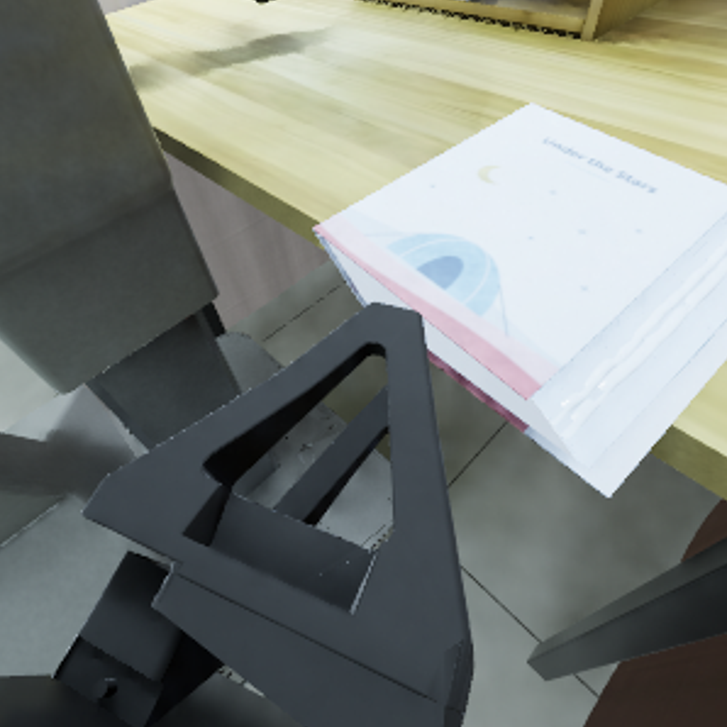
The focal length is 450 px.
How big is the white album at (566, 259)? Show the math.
Physical size ≈ 17.5 cm
Edge pixels: (441, 154), (708, 380)
Size in the image = √((708 - 441)² + (380 - 154)²) = 350 px
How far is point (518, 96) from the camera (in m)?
0.38
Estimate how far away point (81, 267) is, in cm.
31.8
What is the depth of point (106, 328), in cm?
35.6
